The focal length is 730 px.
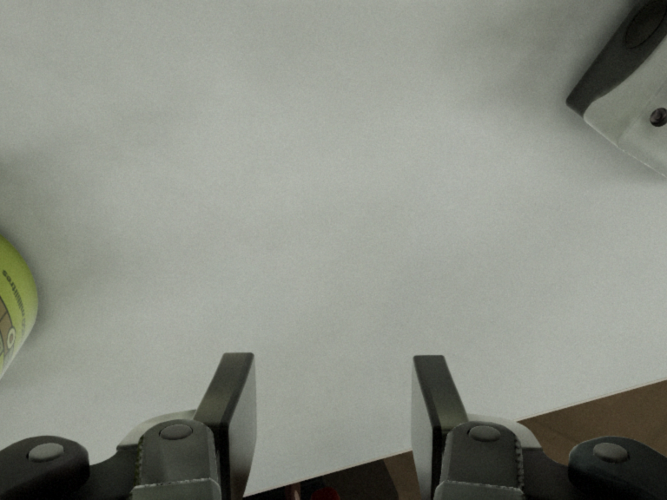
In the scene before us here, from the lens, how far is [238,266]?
0.331m

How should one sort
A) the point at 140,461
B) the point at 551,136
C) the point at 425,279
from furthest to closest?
the point at 425,279 → the point at 551,136 → the point at 140,461

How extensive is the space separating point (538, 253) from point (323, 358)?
11.3cm

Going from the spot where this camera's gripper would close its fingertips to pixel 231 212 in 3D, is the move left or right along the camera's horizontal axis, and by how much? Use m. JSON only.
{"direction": "left", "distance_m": 0.045}

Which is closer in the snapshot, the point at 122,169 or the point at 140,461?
the point at 140,461

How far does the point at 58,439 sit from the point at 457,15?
225mm

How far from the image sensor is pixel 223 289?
0.336m

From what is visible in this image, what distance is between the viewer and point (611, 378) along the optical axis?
36.3cm

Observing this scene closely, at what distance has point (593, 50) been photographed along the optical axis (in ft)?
0.947

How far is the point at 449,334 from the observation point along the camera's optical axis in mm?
349

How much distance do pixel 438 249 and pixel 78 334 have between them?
17.4 centimetres

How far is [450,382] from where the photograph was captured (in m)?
0.144

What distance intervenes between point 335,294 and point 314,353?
0.035m

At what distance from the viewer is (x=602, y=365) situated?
0.359 m

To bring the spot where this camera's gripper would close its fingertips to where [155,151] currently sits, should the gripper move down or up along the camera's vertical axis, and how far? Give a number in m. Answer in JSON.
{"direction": "up", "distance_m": 0.074}

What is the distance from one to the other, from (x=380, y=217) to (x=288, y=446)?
0.138 metres

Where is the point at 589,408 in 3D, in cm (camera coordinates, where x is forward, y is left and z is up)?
(128.7, -45.5, -28.2)

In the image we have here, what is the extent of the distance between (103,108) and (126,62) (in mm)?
22

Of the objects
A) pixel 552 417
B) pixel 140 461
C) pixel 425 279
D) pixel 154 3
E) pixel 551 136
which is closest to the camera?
pixel 140 461

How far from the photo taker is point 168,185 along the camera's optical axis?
312 millimetres

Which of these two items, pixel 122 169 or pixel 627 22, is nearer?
pixel 627 22

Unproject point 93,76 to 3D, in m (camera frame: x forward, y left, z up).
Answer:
(0.291, 0.096, 0.069)

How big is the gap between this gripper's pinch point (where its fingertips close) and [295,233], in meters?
0.166

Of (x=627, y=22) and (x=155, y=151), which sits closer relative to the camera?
(x=627, y=22)

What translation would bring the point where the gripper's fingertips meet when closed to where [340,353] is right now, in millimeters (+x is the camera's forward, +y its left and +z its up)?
(190, -4, -18)

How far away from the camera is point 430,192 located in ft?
1.035

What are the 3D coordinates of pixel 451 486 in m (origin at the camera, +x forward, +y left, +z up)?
(0.093, -0.015, -0.030)
